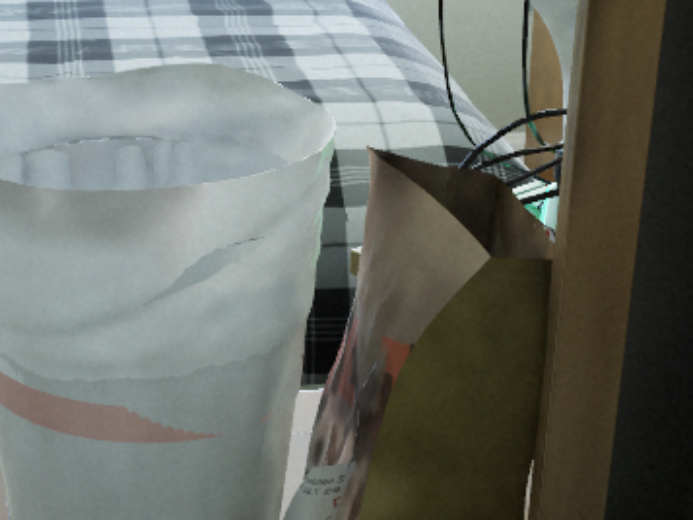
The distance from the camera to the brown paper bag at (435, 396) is 102 centimetres.
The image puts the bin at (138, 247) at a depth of 92 centimetres.
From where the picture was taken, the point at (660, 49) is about 93 centimetres away.
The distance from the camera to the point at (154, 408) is 97 centimetres.
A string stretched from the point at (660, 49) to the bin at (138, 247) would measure 30 centimetres.
